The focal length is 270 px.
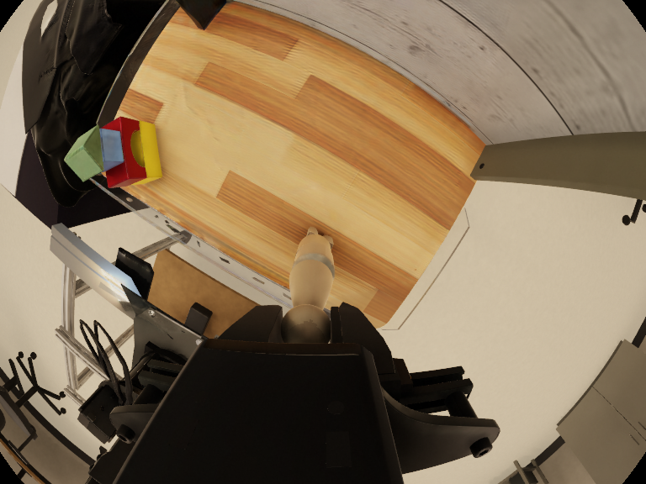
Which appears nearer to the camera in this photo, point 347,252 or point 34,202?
point 347,252

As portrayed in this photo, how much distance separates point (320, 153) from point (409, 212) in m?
0.103

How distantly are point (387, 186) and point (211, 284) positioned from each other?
1.883 ft

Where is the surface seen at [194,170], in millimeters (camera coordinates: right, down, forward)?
(-129, -72, 240)

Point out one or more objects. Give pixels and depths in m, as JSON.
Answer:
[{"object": "blue cube", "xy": [114, 139], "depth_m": 0.164}, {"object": "red arch", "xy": [122, 176], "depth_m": 0.182}, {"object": "green triangular prism", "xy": [83, 154], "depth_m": 0.133}]

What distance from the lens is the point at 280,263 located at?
0.862 feet

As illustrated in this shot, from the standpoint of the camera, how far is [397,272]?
10.47 inches

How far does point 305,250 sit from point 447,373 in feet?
0.411

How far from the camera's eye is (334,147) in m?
0.237

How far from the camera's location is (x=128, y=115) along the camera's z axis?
0.727 feet

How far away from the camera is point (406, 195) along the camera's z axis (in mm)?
247

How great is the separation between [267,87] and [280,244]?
0.156 meters

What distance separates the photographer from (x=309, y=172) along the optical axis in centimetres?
24.2

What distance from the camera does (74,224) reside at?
349mm

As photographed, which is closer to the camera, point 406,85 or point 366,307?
point 406,85

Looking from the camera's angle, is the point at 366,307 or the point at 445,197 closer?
the point at 445,197

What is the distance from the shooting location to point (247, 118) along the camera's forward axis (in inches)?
9.01

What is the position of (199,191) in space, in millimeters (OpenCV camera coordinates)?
(-124, -51, 245)
